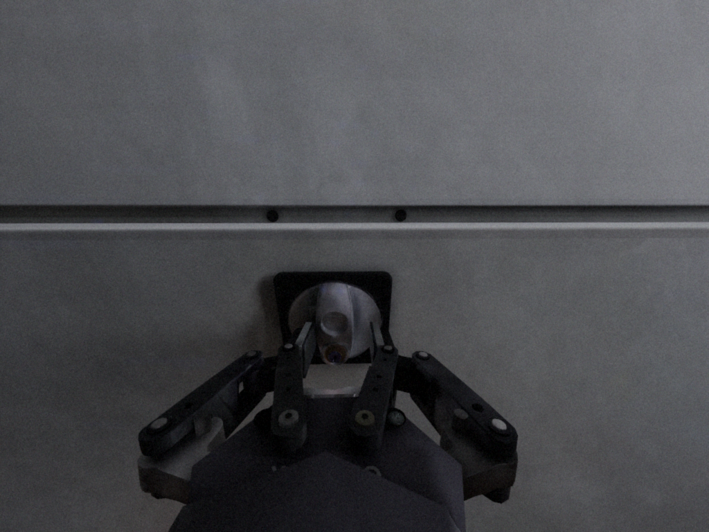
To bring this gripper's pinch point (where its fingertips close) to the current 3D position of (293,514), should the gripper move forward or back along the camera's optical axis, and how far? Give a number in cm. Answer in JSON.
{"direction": "back", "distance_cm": 14.2}

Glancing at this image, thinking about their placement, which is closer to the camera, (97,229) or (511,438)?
(511,438)

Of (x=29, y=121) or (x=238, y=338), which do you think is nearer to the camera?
(x=238, y=338)

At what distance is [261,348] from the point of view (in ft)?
0.66

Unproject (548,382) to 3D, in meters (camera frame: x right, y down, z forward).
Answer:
(0.186, 0.111, 0.226)

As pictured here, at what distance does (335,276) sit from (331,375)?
4.08 inches

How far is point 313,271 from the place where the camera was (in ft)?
0.57

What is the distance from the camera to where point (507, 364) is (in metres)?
0.22

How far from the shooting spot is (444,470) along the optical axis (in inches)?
2.88

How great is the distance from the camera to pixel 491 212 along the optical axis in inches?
11.12

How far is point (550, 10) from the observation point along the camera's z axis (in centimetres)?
22.3

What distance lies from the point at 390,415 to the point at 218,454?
60 millimetres

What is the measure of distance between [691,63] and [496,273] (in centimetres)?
31.5

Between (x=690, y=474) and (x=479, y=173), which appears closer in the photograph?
(x=479, y=173)

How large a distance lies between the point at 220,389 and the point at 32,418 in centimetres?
29.4

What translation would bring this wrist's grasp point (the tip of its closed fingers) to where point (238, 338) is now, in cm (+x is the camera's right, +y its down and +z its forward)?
(-8.7, 0.8, 1.3)

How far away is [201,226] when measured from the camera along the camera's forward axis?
0.16 meters

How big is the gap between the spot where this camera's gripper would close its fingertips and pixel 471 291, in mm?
105

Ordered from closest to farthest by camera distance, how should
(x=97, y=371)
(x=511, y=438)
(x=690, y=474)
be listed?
1. (x=511, y=438)
2. (x=97, y=371)
3. (x=690, y=474)

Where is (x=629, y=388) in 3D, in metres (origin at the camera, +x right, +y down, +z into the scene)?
(0.270, 0.121, 0.233)

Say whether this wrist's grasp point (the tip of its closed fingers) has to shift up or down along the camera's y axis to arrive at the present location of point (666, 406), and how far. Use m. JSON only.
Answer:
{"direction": "down", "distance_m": 0.094}

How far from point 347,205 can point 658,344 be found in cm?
31.3

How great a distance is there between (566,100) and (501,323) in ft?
0.79

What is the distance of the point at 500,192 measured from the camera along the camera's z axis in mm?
260

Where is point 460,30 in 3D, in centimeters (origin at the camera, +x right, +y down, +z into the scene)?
(10.0, -22.3, 22.5)

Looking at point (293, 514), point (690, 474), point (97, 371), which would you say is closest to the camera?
point (293, 514)

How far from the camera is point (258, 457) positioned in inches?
3.02
